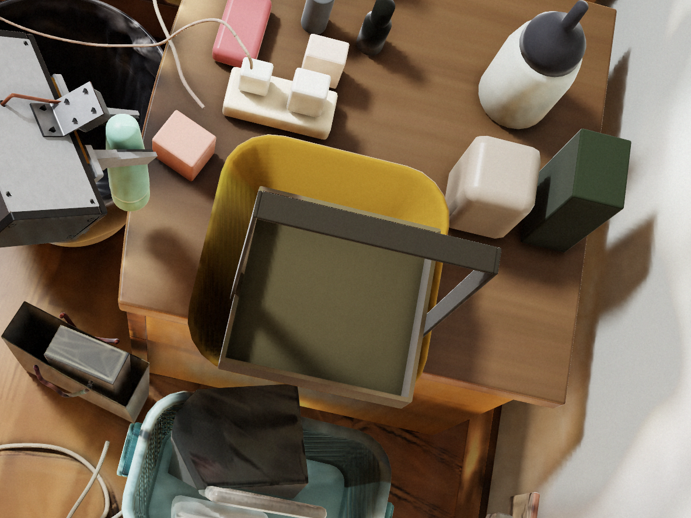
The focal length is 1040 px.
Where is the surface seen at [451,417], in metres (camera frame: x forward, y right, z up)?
(1.324, 0.134, -0.202)

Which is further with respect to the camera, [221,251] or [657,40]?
[657,40]

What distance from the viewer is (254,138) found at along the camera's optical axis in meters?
0.98

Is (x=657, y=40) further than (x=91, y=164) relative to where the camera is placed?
Yes

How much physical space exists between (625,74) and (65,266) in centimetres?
79.4

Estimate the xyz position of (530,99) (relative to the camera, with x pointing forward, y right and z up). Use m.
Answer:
(1.042, 0.184, 0.159)

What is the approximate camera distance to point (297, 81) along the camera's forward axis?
1.00m

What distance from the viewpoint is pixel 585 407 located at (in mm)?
1103

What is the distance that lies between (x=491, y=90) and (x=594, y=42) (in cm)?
16.5

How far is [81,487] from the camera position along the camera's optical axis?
4.556 ft

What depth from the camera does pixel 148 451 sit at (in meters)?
1.27

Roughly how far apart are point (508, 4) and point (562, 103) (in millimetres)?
127

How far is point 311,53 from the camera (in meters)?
1.03

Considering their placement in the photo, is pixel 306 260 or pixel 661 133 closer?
pixel 306 260

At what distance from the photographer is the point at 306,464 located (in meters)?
1.16

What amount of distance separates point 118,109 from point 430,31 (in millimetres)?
418

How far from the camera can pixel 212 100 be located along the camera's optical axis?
106.5 centimetres
